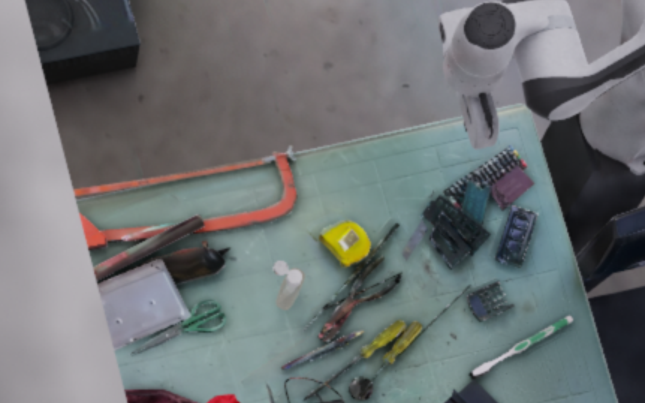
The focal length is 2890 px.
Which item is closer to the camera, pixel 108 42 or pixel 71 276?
pixel 71 276

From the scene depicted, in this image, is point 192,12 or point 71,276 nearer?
point 71,276

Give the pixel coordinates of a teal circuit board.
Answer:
(469, 207)

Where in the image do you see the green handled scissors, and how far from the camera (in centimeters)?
[171,333], 442.6 centimeters

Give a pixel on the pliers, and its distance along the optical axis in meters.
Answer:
(340, 316), 4.461 meters

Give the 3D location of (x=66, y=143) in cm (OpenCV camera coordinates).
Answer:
(-46.7, -10.7, 527.2)

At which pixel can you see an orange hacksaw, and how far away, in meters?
(285, 176), 4.524 meters

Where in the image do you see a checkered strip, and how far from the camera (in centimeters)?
[500, 168], 457.5 centimeters

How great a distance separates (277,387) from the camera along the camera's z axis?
4423 millimetres

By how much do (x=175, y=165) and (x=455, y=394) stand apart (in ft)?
3.752

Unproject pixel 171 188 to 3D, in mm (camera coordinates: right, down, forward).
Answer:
(-236, -21, 4504)

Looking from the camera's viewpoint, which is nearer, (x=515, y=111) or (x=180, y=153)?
(x=515, y=111)

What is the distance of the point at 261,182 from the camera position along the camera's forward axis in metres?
4.525

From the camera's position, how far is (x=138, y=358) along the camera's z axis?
4.411 metres

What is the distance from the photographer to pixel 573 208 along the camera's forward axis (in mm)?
4783

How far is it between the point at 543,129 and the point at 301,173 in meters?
0.984

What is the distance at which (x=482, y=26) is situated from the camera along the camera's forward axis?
4013 millimetres

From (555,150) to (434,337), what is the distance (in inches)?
18.65

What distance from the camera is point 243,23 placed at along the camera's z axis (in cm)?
539.7

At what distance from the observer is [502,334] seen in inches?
176.85

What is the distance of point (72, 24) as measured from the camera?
5.227 metres

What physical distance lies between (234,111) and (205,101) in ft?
0.184
